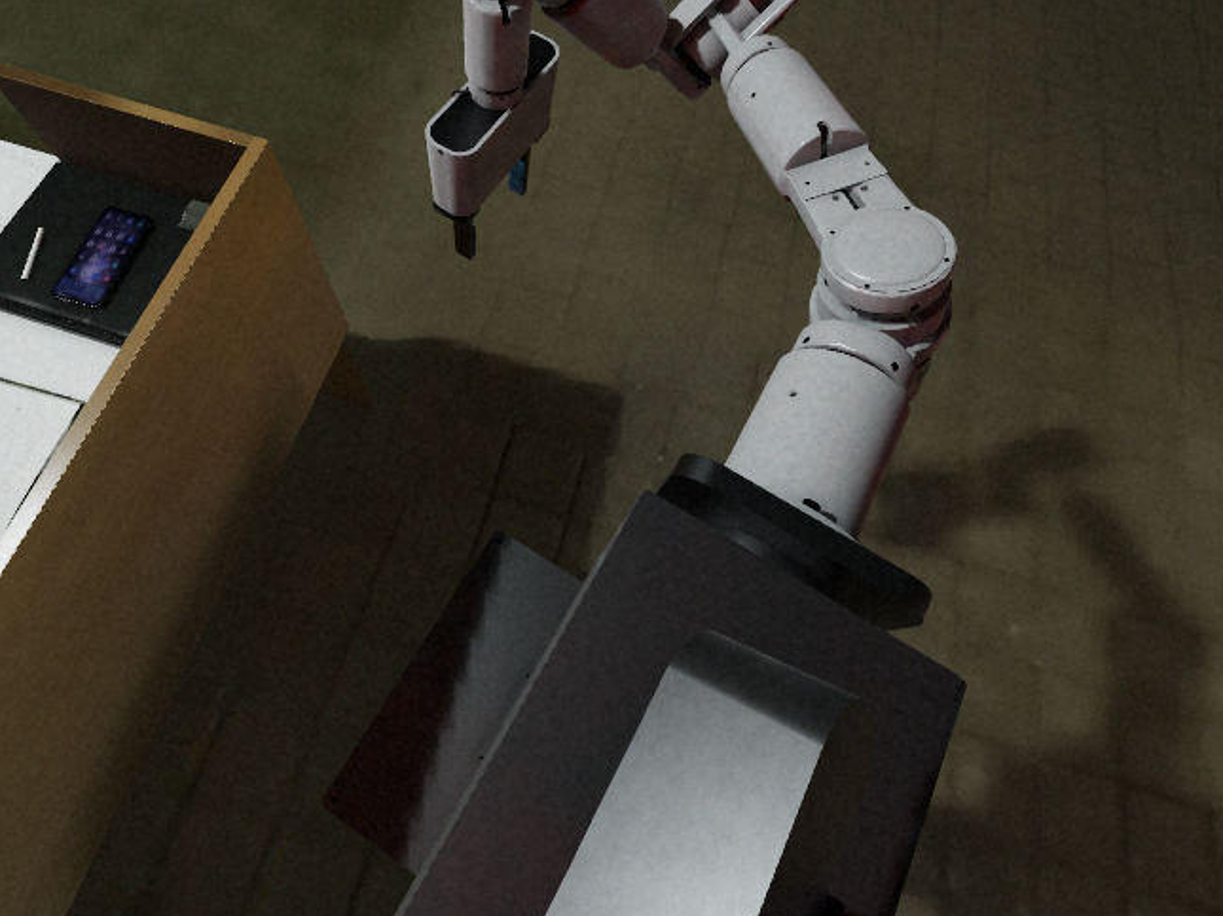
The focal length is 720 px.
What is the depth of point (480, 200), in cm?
66.9
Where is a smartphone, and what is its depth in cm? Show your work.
Pixel: (95, 285)
Edges: (73, 303), (133, 212)
Apparent size = sqrt((133 - 73)**2 + (303 - 212)**2) = 109 px
Real size ~ 16.4 cm
Depth = focal length * real size / apparent size = 720 * 16.4 / 109 = 108.3 cm
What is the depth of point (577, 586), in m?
1.46
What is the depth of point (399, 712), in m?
1.34
